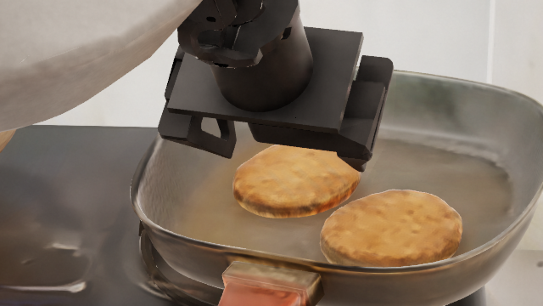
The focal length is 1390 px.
Input: Find the depth of the spot at (331,106).
Output: 77.8 centimeters.
Input: From this vantage point, how far off is the spot at (290,127)?
Output: 78.3 centimeters.
Input: Give me the range from the camera to the spot at (39,57).
Output: Maybe 58.8 centimeters.
Input: Does the camera see the spot at (289,264) from a shorter distance than the spot at (386,149)?
Output: Yes
Input: Could you estimate how far the spot at (353,112) is from the camera?
Output: Its depth is about 80.0 centimeters.
Input: Measure how far the spot at (353,112) and the spot at (39,57) are from each other.
Output: That's roughly 25.8 centimeters.
Input: Report the depth value at the spot at (335,239).
Output: The camera is 81.4 centimeters from the spot at (335,239).
Input: what's the real distance the spot at (290,127) to the spot at (289,264)
Output: Around 8.0 centimeters, point to point.
